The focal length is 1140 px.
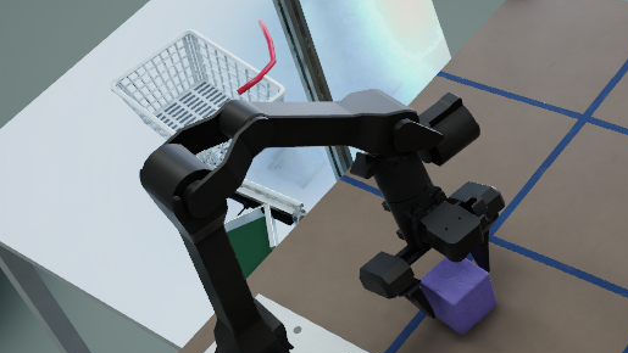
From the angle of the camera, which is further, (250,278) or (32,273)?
(32,273)

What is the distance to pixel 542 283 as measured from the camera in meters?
1.375

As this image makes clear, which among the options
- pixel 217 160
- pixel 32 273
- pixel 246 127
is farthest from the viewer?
pixel 32 273

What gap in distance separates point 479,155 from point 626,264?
27.9 centimetres

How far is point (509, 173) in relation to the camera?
1.518 m

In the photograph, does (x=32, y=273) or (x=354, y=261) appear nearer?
(x=354, y=261)

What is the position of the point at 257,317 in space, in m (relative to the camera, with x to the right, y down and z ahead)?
(-0.060, 0.151, 1.225)

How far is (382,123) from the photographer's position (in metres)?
1.192

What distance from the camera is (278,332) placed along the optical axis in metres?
1.240

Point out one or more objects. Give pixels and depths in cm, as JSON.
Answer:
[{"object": "white basket", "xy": [214, 97], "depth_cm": 194.8}]

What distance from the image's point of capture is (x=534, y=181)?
1.495 meters

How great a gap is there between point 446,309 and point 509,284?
10.0 centimetres

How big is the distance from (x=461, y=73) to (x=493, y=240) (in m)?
0.338

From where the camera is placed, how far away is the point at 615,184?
1454 millimetres

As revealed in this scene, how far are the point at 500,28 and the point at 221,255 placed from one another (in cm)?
76.0

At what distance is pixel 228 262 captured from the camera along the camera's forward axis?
1.162 m

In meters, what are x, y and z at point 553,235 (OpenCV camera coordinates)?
(0.297, 0.074, 1.422)

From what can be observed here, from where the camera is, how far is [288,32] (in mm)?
1470
